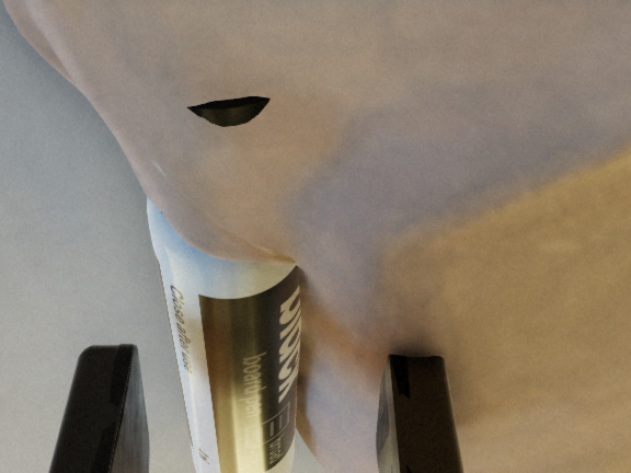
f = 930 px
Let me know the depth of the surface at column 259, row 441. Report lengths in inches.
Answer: 5.5 inches.
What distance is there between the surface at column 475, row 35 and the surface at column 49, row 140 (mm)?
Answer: 60 millimetres.
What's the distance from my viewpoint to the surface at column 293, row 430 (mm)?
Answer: 152 millimetres.
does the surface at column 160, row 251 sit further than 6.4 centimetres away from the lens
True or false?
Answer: True.
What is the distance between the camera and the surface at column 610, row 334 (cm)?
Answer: 11.9 centimetres.
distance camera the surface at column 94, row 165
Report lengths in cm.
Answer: 11.1 centimetres.
